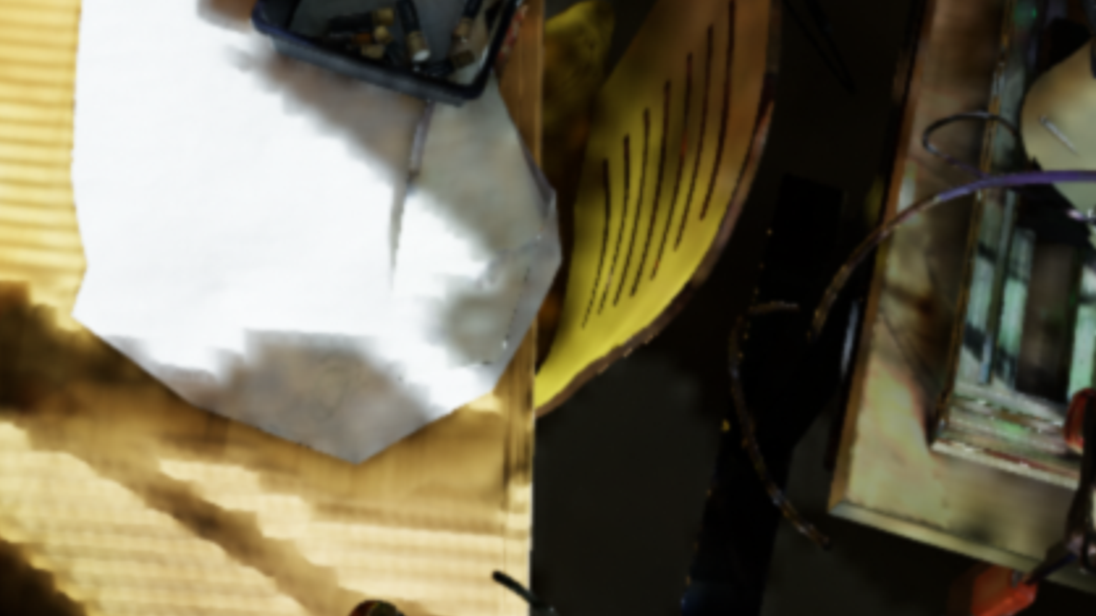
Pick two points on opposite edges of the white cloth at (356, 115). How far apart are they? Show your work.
Actual span ≈ 31.2 cm
Edge pixels: (76, 101), (516, 123)
Span in the image = √((516 − 76)² + (123 − 101)²) = 441 px
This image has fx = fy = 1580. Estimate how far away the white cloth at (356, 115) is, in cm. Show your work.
Depth = focal length × actual span ÷ span in the image = 1580 × 31.2 ÷ 441 = 111.8 cm
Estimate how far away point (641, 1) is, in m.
2.129
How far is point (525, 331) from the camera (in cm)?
105.9
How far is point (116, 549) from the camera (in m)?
0.979
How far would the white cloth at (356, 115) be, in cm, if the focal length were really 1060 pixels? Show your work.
Depth = focal length × actual span ÷ span in the image = 1060 × 31.2 ÷ 441 = 75.0 cm
